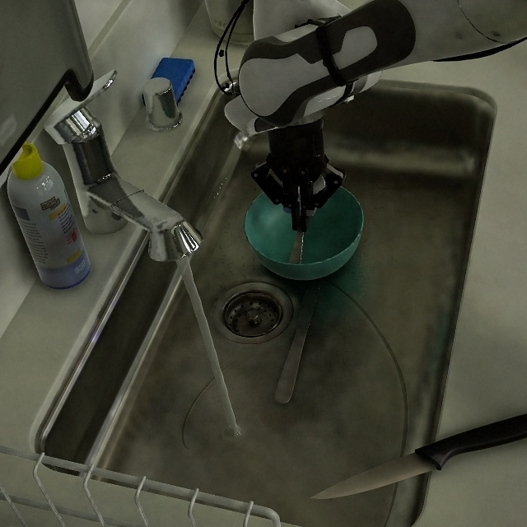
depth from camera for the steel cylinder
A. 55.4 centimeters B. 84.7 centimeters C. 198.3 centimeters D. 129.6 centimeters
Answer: D
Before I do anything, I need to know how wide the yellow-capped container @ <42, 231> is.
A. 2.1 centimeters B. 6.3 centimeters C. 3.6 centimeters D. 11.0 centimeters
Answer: B
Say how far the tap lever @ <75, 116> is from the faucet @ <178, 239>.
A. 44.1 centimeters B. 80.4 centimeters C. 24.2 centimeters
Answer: C
